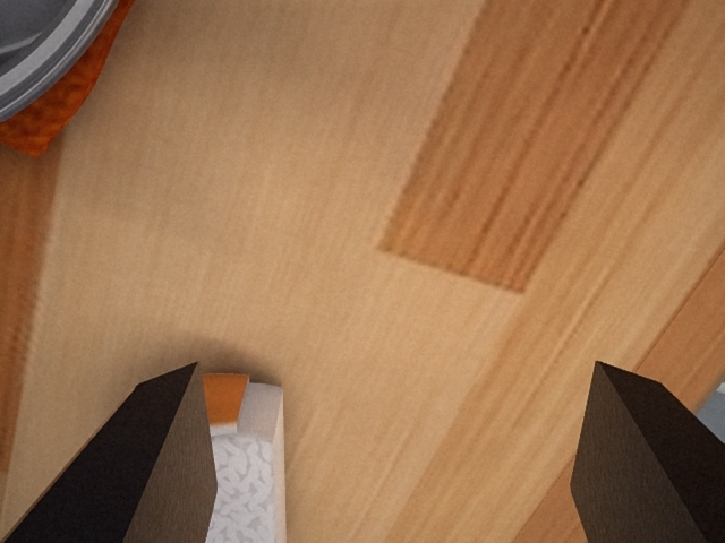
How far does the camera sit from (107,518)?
65 mm

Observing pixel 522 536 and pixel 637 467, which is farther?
pixel 522 536

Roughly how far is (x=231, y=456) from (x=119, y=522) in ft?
0.23

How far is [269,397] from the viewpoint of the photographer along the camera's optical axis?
0.476 feet

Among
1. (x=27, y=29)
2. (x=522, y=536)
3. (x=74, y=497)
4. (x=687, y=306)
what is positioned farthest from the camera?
(x=522, y=536)

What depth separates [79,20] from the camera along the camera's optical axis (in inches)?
3.22

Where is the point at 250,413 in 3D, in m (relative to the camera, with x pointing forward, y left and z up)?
(0.140, 0.024, -0.030)

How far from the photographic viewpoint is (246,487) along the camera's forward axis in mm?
139

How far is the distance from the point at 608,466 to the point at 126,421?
0.207 ft

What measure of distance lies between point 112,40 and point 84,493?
0.259 ft

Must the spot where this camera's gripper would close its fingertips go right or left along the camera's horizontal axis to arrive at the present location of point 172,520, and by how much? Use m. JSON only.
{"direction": "left", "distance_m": 0.028}

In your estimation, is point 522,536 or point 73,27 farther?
point 522,536

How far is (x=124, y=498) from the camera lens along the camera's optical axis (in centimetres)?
6.8

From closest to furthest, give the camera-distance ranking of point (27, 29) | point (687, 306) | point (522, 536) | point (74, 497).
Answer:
point (74, 497)
point (27, 29)
point (687, 306)
point (522, 536)

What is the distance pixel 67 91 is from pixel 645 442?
0.10 m

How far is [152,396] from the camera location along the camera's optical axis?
0.276 feet

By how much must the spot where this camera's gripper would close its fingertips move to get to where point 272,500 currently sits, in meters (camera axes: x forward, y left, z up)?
(0.045, 0.024, -0.025)

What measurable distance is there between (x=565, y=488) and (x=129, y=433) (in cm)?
12.1

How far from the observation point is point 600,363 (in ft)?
0.30

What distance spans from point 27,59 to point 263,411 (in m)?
0.08

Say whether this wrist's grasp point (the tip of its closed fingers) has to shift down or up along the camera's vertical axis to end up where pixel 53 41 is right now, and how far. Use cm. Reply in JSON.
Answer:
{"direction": "up", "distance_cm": 5.4}

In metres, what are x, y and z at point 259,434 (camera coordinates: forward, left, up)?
(0.134, 0.021, -0.034)

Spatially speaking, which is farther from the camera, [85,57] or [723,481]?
[85,57]

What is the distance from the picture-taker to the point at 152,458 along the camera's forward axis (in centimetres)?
7.3

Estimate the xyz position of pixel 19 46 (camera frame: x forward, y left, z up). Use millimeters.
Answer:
(108, 56, 37)

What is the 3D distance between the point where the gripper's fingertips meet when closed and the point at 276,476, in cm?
5.6

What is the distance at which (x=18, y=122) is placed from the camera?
0.12 meters
